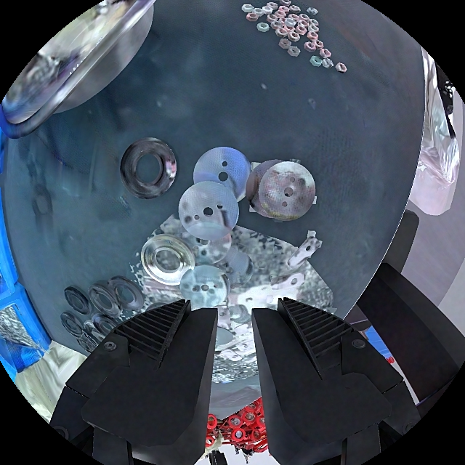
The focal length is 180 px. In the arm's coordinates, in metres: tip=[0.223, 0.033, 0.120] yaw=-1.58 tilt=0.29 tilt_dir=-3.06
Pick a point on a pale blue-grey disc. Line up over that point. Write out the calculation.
Pale blue-grey disc: at (218, 275)
Where the gripper would land: (232, 262)
Error right in the image ≈ -0.012 m
Error up in the image ≈ -0.008 m
Image right, in the arm's axes = (cos(yaw), sin(yaw)) = (cos(-1.58), sin(-1.58)) = (-0.009, -1.000)
Image up, in the arm's axes = (-sin(yaw), cos(yaw)) = (1.000, -0.009)
Move = error right · image right + error up · image up = -0.012 · (-0.009, -1.000) + (-0.008) · (1.000, -0.009) = (-0.008, 0.012) m
Goal = tip + move = (0.223, 0.033) + (-0.008, 0.012) = (0.215, 0.045) m
Length of the move = √((-0.008)² + 0.012²) = 0.014 m
Lined up before the move (within 0.02 m)? 0.014 < 0.02, so yes
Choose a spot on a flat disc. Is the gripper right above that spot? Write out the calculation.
Flat disc: at (269, 194)
Where the gripper would land: (232, 262)
Error right in the image ≈ 0.027 m
Error up in the image ≈ 0.059 m
Image right, in the arm's axes = (cos(yaw), sin(yaw)) = (cos(-1.58), sin(-1.58)) = (-0.009, -1.000)
Image up, in the arm's axes = (-sin(yaw), cos(yaw)) = (1.000, -0.009)
Move = error right · image right + error up · image up = 0.027 · (-0.009, -1.000) + 0.059 · (1.000, -0.009) = (0.059, -0.028) m
Goal = tip + move = (0.223, 0.033) + (0.059, -0.028) = (0.282, 0.005) m
Length of the move = √(0.059² + (-0.028)²) = 0.065 m
Lined up (within 0.02 m)? 0.065 ≥ 0.02, so no
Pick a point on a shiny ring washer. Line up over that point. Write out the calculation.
Shiny ring washer: at (173, 243)
Where the gripper would land: (232, 262)
Error right in the image ≈ -0.047 m
Error up in the image ≈ 0.022 m
Image right, in the arm's axes = (cos(yaw), sin(yaw)) = (cos(-1.58), sin(-1.58)) = (-0.009, -1.000)
Image up, in the arm's axes = (-sin(yaw), cos(yaw)) = (1.000, -0.009)
Move = error right · image right + error up · image up = -0.047 · (-0.009, -1.000) + 0.022 · (1.000, -0.009) = (0.022, 0.047) m
Goal = tip + move = (0.223, 0.033) + (0.022, 0.047) = (0.245, 0.080) m
Length of the move = √(0.022² + 0.047²) = 0.052 m
Lined up before the move (within 0.02 m)? 0.052 ≥ 0.02, so no
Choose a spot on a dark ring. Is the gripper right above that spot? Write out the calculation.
Dark ring: at (134, 185)
Where the gripper would land: (232, 262)
Error right in the image ≈ -0.078 m
Error up in the image ≈ 0.069 m
Image right, in the arm's axes = (cos(yaw), sin(yaw)) = (cos(-1.58), sin(-1.58)) = (-0.009, -1.000)
Image up, in the arm's axes = (-sin(yaw), cos(yaw)) = (1.000, -0.009)
Move = error right · image right + error up · image up = -0.078 · (-0.009, -1.000) + 0.069 · (1.000, -0.009) = (0.070, 0.077) m
Goal = tip + move = (0.223, 0.033) + (0.070, 0.077) = (0.293, 0.110) m
Length of the move = √(0.070² + 0.077²) = 0.104 m
Lined up (within 0.02 m)? 0.104 ≥ 0.02, so no
